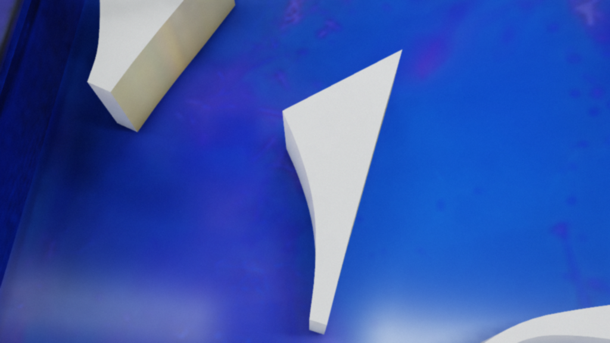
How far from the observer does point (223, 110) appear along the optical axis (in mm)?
779

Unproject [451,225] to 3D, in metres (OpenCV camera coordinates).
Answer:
(0.170, 0.063, 0.728)

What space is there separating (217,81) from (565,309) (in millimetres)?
491

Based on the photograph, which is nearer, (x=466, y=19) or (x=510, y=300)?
(x=510, y=300)

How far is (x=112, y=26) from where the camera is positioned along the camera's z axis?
69.4 cm

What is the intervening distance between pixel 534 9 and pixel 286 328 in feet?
1.699

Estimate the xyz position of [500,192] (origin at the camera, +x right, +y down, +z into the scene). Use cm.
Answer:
(23.1, 2.4, 74.1)

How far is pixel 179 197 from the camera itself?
743mm

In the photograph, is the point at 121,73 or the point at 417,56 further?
the point at 417,56

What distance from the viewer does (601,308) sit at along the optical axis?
23.10 inches

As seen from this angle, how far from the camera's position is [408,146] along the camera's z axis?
76.1 cm

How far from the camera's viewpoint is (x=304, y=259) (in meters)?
0.717

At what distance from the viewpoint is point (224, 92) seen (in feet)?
2.584

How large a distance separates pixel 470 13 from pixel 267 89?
0.285 m

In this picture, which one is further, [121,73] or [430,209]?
[430,209]

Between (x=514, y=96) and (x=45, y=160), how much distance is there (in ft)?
1.909

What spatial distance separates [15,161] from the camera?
2.322ft

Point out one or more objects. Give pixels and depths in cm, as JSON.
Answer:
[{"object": "white tapered block", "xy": [345, 138], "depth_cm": 64.7}]
